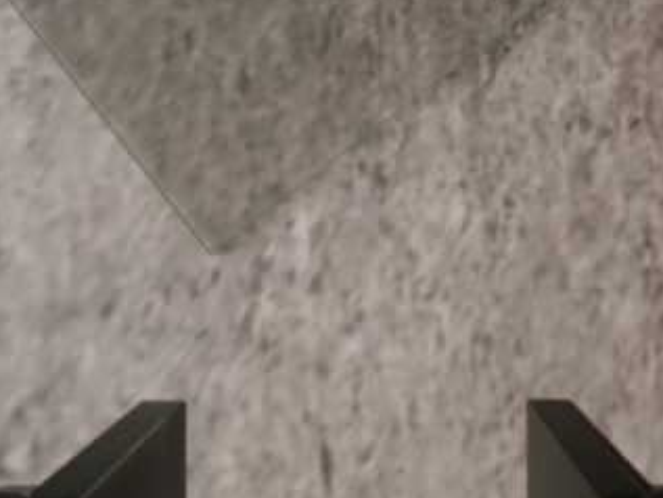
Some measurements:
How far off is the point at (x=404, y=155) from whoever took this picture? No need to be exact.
The point at (x=404, y=155) sits about 21 centimetres away.
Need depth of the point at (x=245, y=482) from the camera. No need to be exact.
That's 22 centimetres.
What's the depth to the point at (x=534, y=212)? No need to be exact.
Estimated at 21 centimetres.
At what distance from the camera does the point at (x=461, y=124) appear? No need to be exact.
Roughly 21 centimetres.
